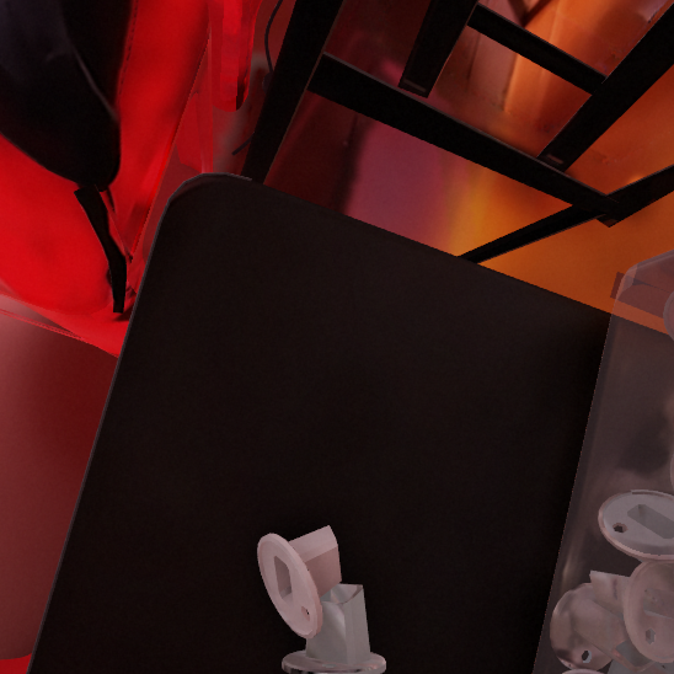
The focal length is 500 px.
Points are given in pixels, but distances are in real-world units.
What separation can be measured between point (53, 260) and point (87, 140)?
0.098 metres

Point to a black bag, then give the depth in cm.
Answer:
(63, 9), 36.5 cm

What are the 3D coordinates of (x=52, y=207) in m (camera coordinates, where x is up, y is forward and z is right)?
(0.104, 0.407, -0.231)

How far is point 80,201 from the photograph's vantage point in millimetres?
392

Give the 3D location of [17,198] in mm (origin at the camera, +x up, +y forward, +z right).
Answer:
(109, 400, -255)

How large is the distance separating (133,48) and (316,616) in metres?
0.469

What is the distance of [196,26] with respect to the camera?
454mm

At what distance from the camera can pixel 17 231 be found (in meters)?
0.398

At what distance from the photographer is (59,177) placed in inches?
16.17

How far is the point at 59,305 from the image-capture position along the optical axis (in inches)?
15.92

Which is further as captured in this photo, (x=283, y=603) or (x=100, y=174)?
(x=100, y=174)

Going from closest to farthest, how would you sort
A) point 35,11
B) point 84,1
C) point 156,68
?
point 35,11
point 84,1
point 156,68

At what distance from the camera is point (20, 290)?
39.6 cm

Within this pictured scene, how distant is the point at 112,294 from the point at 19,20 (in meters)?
0.192

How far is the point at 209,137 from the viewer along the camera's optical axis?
2.141 feet

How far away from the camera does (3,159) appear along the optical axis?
40.0 centimetres

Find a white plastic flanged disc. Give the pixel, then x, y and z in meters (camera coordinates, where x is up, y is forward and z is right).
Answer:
(299,576), at (-0.072, 0.147, -0.012)

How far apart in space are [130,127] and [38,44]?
8.6cm

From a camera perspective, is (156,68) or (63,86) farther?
(156,68)
